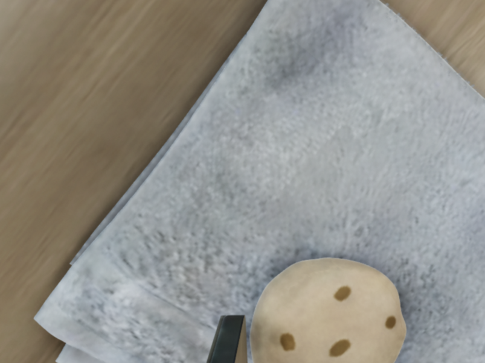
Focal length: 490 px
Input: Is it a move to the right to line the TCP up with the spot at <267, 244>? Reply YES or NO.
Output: NO
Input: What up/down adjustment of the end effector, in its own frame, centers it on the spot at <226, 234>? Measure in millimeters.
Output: up 27mm
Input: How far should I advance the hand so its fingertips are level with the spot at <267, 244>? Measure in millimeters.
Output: 14mm
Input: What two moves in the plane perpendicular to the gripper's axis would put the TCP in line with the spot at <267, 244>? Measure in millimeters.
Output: left 38mm and up 23mm
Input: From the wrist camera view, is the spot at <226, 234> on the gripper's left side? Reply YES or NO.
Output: YES
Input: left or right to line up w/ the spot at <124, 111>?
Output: left
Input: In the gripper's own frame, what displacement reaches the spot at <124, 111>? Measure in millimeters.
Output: left 94mm, up 69mm and forward 45mm
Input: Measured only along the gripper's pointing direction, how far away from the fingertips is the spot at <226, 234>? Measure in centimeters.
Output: 1.4cm
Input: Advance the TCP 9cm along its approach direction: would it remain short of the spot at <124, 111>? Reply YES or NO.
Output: NO
